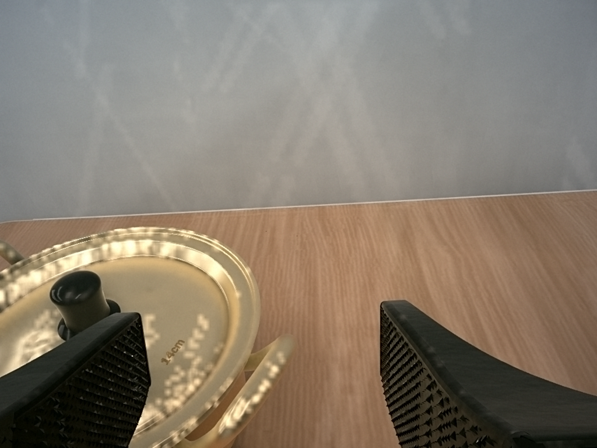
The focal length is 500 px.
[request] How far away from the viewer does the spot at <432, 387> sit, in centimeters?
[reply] Estimated at 8 cm.
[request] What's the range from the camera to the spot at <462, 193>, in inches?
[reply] I'd say 17 in.
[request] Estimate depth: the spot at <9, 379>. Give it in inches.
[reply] It's roughly 3 in from the lens.
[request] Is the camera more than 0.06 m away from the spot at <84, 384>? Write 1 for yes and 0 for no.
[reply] 1
